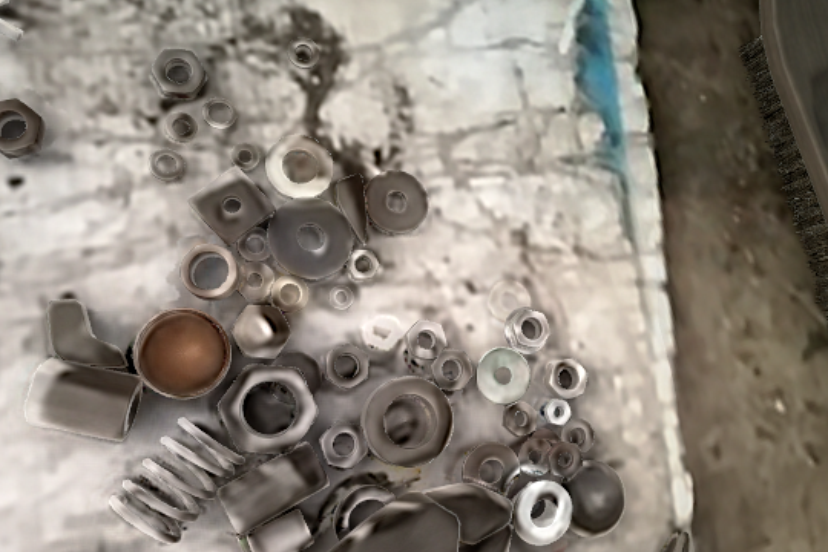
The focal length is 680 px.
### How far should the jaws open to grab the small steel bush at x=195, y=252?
1.6 centimetres

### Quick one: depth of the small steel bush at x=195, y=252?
19.0 centimetres

